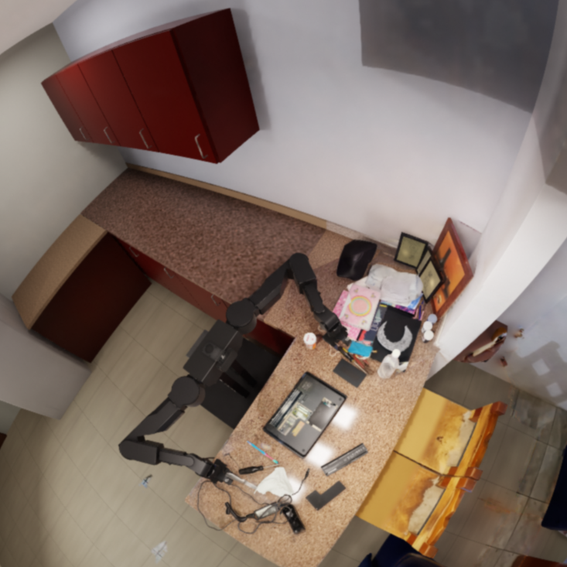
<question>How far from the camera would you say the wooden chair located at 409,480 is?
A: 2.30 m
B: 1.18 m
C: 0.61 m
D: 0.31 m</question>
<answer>B</answer>
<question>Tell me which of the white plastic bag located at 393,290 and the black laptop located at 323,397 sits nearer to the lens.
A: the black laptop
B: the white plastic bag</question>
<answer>A</answer>
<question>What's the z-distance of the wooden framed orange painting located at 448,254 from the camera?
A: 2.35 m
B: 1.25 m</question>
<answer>B</answer>
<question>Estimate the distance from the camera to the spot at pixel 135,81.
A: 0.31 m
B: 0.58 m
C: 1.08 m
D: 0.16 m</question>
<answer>C</answer>
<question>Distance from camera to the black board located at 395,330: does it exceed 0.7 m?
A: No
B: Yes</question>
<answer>B</answer>
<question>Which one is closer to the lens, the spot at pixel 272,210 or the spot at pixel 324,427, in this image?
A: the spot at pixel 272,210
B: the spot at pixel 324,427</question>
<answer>B</answer>
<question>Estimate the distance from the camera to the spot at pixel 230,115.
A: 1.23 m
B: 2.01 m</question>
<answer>A</answer>
